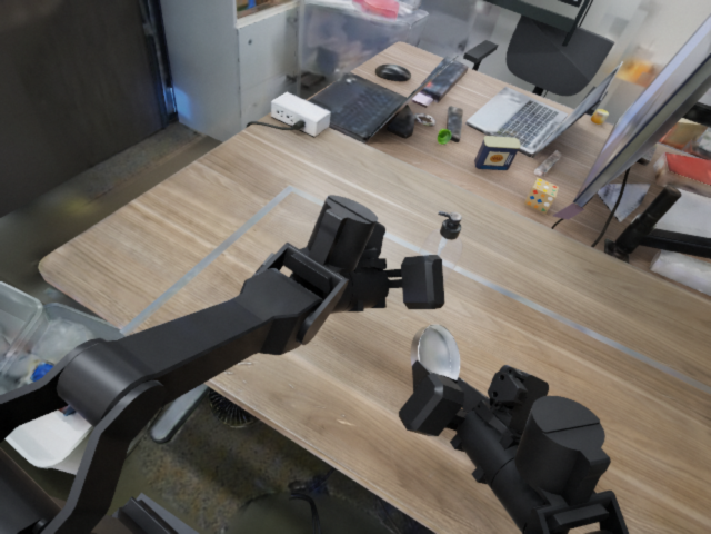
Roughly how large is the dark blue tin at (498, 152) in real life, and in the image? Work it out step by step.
Actual size ≈ 10.2 cm
Edges: (477, 151), (515, 154)
Apparent size = √((515 - 477)² + (154 - 151)²) = 38 px
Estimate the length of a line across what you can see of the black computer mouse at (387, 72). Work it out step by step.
Actual size ≈ 11.8 cm
Edges: (375, 72), (409, 72)
Apparent size = 409 - 375 = 34 px
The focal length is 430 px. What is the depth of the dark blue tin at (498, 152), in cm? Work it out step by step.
Depth = focal length × actual size / apparent size = 430 × 10.2 / 38 = 115.4 cm
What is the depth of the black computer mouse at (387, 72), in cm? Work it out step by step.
Depth = focal length × actual size / apparent size = 430 × 11.8 / 34 = 149.2 cm
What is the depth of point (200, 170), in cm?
96.2
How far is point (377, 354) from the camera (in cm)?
73.5
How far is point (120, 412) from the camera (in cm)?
22.6
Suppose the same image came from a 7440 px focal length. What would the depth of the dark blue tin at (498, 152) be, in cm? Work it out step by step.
Depth = focal length × actual size / apparent size = 7440 × 10.2 / 38 = 1997.1 cm
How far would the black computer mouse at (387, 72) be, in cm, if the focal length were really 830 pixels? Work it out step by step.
Depth = focal length × actual size / apparent size = 830 × 11.8 / 34 = 288.1 cm
